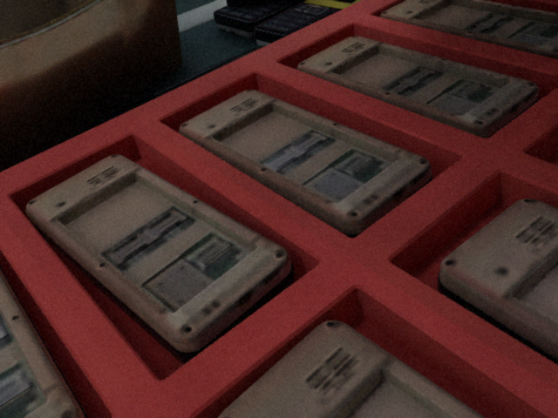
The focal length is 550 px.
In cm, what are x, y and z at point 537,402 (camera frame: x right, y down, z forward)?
(6.0, 4.5, 12.8)

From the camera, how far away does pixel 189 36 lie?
1.398 feet

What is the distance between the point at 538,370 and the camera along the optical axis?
0.441 ft

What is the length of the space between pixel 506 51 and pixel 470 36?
0.028 metres

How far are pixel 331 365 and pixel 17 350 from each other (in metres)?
0.099

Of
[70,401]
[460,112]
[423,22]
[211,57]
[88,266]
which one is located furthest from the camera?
[211,57]

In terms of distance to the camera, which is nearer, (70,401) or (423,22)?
(70,401)

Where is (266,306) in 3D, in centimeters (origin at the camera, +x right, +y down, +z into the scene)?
(-0.4, 2.9, 16.3)

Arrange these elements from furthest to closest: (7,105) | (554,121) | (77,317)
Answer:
(7,105), (554,121), (77,317)

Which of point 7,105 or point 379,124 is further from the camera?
point 7,105

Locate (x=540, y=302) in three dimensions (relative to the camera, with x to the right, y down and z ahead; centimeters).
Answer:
(7.4, 2.7, 15.6)

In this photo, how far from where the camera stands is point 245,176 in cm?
21.7

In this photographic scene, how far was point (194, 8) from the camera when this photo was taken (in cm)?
48.6

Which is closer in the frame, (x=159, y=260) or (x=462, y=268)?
(x=462, y=268)

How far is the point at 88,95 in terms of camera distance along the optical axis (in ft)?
1.045

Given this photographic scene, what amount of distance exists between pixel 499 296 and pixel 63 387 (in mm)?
124

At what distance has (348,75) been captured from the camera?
0.927 feet

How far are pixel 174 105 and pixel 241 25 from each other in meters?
0.151

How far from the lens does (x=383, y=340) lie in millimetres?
165

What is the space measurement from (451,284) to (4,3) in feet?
1.159

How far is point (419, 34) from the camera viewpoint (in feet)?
0.973

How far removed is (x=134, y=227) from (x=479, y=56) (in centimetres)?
18.4

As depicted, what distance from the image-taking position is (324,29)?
0.321 m
